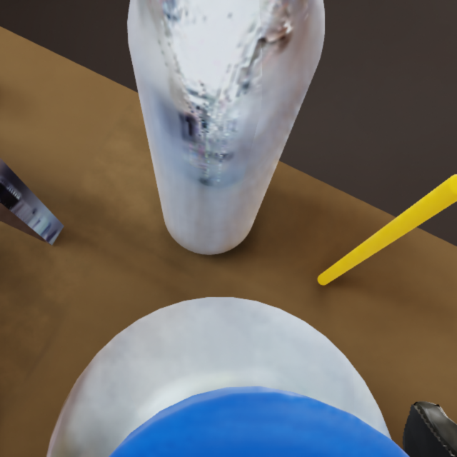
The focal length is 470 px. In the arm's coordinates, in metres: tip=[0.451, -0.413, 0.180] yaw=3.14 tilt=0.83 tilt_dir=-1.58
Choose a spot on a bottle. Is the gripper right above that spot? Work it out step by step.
Bottle: at (186, 52)
Spot straight below the gripper: (199, 394)
Gap right in the image ≈ -0.002 m
Gap up in the image ≈ 0.077 m
Image right, in the arm's axes = (cos(yaw), sin(yaw)) = (cos(3.14), sin(3.14)) = (-1.000, 0.002)
Image up, in the arm's axes = (-sin(yaw), cos(yaw)) = (-0.002, -1.000)
Move = gap right * image right + gap up * image up = -0.002 * (-1.000, 0.002) + 0.077 * (-0.002, -1.000) = (0.002, -0.077) m
New position = tip + move = (0.451, -0.413) + (0.002, -0.077) = (0.453, -0.490) m
Length of the move = sqrt(0.002^2 + (-0.077)^2) = 0.077 m
Lined up (within 0.02 m)? 0.077 >= 0.02, so no
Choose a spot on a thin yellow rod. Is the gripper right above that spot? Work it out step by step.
Thin yellow rod: at (422, 207)
Spot straight below the gripper: (199, 394)
Gap right in the image ≈ 0.064 m
Gap up in the image ≈ 0.054 m
Image right, in the arm's axes = (cos(yaw), sin(yaw)) = (cos(3.14), sin(3.14)) = (-1.000, 0.002)
Image up, in the arm's axes = (-sin(yaw), cos(yaw)) = (-0.002, -1.000)
Move = gap right * image right + gap up * image up = 0.064 * (-1.000, 0.002) + 0.054 * (-0.002, -1.000) = (-0.064, -0.054) m
New position = tip + move = (0.451, -0.413) + (-0.064, -0.054) = (0.387, -0.467) m
Length of the move = sqrt((-0.064)^2 + (-0.054)^2) = 0.084 m
Lined up (within 0.02 m)? 0.084 >= 0.02, so no
